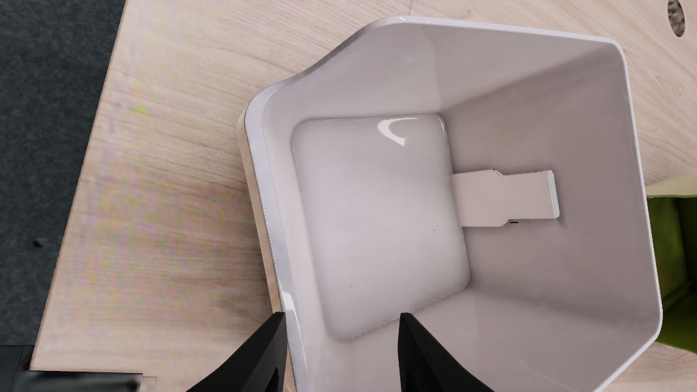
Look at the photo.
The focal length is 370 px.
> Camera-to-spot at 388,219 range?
226 millimeters
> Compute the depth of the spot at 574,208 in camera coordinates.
190 millimeters
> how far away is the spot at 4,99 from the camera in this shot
615 millimeters
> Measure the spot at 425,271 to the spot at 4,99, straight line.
753 millimeters
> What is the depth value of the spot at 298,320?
139 millimeters
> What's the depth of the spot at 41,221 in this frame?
631 millimeters
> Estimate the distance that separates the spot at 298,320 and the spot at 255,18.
156 millimeters
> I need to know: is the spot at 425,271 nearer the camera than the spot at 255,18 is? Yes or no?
no
